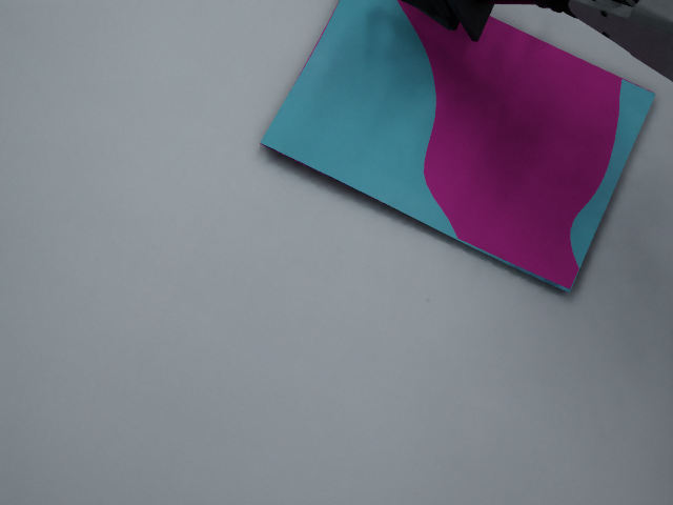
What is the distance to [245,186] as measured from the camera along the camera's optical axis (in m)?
0.838

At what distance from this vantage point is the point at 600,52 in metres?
0.888

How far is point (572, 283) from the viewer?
2.686 ft

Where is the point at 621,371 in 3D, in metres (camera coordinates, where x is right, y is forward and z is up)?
(0.247, 0.810, -0.103)

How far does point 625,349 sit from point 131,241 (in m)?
0.441

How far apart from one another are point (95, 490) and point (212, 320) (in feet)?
0.554

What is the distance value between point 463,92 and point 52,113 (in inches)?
14.81

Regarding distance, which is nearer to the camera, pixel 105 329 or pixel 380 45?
pixel 105 329

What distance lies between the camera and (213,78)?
2.833ft

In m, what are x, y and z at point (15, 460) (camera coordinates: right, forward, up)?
(-0.264, 0.768, -0.171)

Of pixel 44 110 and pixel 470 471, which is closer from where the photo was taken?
pixel 470 471

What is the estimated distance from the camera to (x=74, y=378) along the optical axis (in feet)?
2.583

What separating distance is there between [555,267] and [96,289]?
401 mm

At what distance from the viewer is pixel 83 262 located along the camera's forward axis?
2.668ft

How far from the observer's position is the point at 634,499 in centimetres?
78.2

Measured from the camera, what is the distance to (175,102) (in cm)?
85.6
